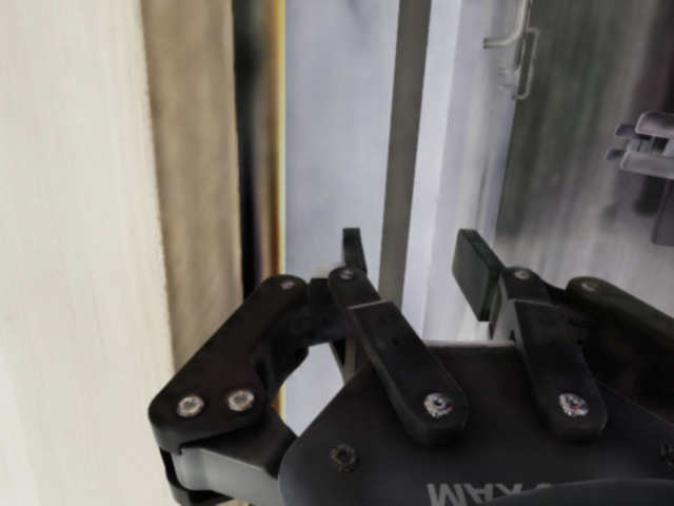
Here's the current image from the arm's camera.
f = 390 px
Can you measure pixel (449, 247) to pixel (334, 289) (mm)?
223

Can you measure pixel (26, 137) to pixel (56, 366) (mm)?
108

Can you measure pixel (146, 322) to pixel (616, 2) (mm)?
917

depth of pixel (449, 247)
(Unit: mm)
320

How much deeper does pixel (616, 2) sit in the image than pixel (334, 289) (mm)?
579

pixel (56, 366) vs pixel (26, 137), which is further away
pixel (56, 366)

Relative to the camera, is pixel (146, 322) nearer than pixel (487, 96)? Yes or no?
yes

